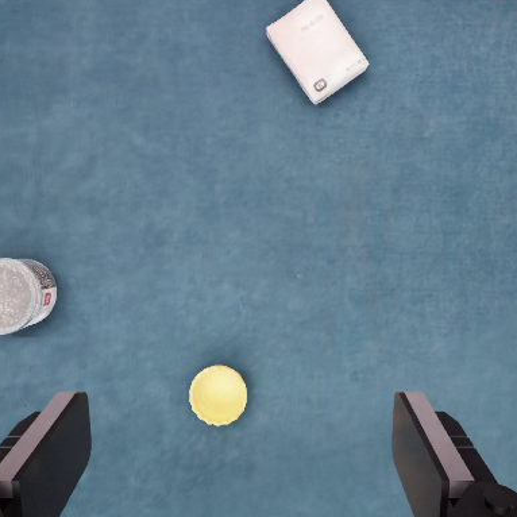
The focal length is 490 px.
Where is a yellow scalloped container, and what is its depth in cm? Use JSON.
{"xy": [223, 401], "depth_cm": 41.1}
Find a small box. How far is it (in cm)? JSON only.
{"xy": [336, 61], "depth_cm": 39.3}
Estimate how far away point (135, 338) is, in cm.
41.9
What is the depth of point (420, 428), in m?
0.12
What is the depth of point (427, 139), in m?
0.41
